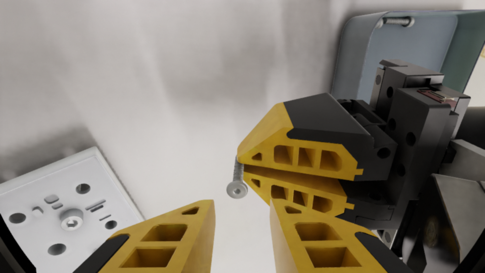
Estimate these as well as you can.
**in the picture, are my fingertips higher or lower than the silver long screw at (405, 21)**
In the picture, the fingertips appear lower than the silver long screw at (405, 21).

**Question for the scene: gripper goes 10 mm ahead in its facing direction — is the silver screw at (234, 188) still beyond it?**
Yes

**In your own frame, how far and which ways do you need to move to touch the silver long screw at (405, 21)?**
The silver long screw at (405, 21) is 203 mm to the right, 48 mm up and 262 mm forward.

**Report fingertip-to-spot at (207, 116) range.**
Something like 150 mm.

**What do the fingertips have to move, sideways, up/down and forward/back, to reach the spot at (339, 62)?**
Move 113 mm to the right, 8 mm up and 217 mm forward.

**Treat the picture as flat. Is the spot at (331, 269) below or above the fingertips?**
In the picture, the spot at (331, 269) is below the fingertips.

